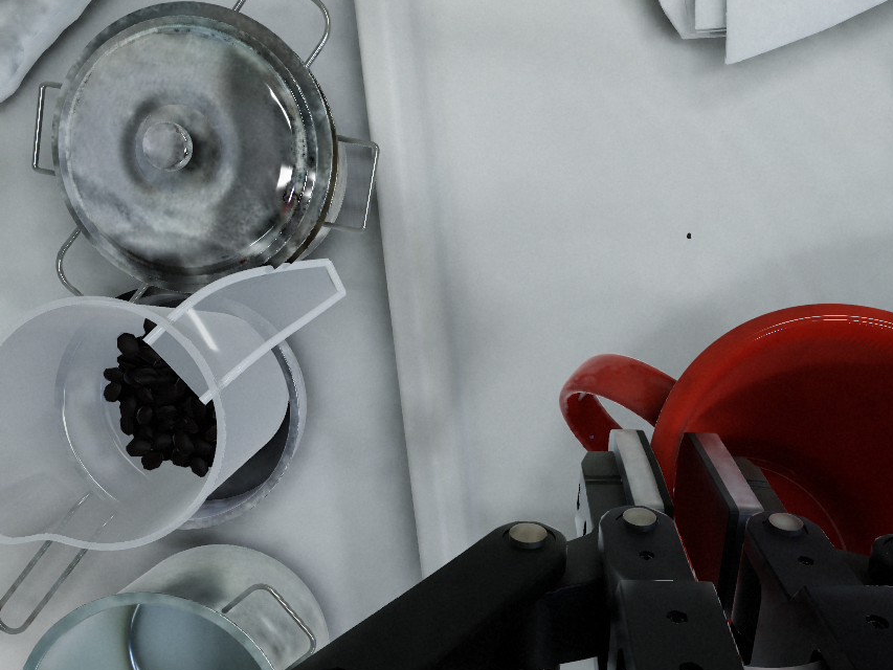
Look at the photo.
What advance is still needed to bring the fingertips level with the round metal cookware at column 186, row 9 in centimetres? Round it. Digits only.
14

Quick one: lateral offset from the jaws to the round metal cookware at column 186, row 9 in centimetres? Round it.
left 15

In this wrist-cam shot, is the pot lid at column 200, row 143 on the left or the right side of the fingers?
left

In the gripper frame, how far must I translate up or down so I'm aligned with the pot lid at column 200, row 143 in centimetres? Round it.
up 6

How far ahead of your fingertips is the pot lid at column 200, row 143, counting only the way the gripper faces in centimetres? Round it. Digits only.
13

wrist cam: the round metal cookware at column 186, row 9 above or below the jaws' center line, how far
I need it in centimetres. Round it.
up 11

